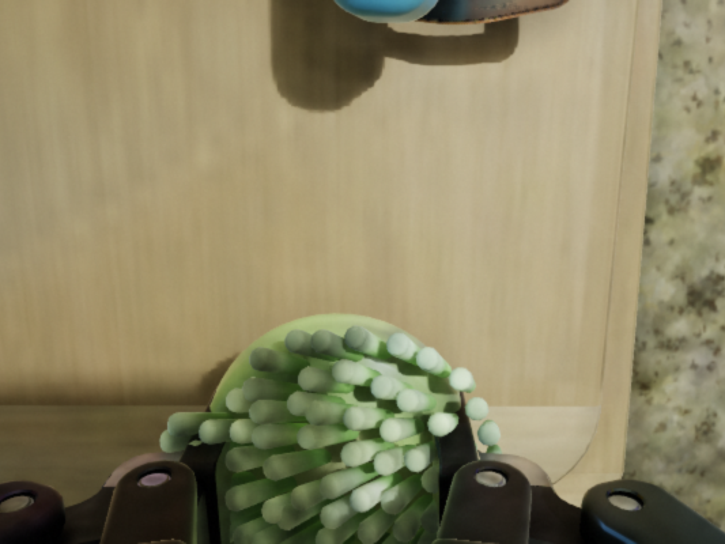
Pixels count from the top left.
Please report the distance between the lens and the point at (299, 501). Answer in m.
0.116 m
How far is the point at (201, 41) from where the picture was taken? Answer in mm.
179 mm
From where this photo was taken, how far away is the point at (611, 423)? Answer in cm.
22.0 cm
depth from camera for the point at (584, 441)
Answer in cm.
20.4 cm
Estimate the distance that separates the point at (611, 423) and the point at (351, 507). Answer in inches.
5.1 in
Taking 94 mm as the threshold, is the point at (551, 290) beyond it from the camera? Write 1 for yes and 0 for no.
1
